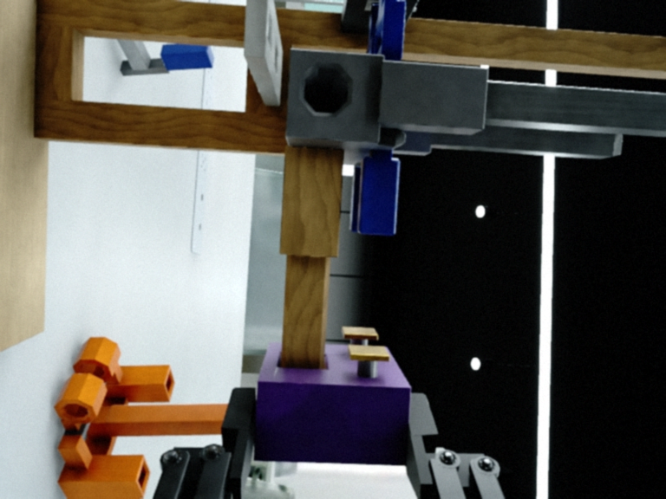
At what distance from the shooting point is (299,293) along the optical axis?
0.181 m

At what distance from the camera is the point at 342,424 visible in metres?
0.167

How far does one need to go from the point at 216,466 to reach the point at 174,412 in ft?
0.641

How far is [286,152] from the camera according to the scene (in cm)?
17.3

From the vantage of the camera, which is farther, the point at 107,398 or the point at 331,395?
the point at 107,398

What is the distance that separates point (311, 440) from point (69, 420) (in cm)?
18.9

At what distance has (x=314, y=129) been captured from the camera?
5.94 inches

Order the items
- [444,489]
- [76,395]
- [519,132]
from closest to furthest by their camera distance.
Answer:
1. [444,489]
2. [519,132]
3. [76,395]

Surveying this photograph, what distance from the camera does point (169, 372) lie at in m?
0.366

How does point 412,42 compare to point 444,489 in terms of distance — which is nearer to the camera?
point 444,489

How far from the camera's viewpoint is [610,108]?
15.3 cm

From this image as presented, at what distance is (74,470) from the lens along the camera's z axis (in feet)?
1.006

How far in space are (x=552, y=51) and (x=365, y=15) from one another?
0.273 ft

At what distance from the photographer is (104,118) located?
0.755 feet

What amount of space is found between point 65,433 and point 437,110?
264 mm

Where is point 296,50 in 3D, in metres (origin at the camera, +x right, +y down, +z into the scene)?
(-0.010, -0.052, 0.149)

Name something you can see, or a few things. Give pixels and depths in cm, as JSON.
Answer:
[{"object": "orange bracket", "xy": [101, 393], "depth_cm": 30.3}, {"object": "blue bar", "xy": [376, 207], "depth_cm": 17.0}, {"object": "purple block", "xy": [306, 403], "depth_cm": 16.6}]

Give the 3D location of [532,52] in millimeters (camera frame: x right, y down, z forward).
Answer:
(82, -81, 235)
